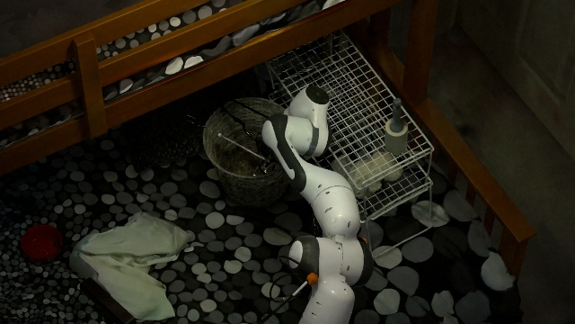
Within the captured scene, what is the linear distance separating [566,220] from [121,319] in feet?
7.54

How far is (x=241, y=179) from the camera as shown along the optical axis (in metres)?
3.96

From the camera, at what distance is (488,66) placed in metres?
5.51

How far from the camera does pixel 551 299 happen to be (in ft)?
16.06

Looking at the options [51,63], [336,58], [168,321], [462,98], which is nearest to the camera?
[51,63]

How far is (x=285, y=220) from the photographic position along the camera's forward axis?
13.617 feet

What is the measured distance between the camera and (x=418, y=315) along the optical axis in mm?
4077

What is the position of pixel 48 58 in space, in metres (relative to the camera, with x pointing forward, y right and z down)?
(3.244, -0.563, -0.243)

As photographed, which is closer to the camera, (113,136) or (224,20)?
(224,20)

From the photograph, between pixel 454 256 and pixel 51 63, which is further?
pixel 454 256

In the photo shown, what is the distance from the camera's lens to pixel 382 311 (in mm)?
4030

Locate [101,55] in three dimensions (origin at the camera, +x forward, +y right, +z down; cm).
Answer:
(338.8, -45.9, -26.2)

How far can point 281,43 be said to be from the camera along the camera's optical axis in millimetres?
3678

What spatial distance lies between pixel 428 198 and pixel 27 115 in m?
1.34

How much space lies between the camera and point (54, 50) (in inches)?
127.27

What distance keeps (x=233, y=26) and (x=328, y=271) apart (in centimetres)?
68.4

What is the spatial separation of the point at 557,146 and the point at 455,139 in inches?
49.31

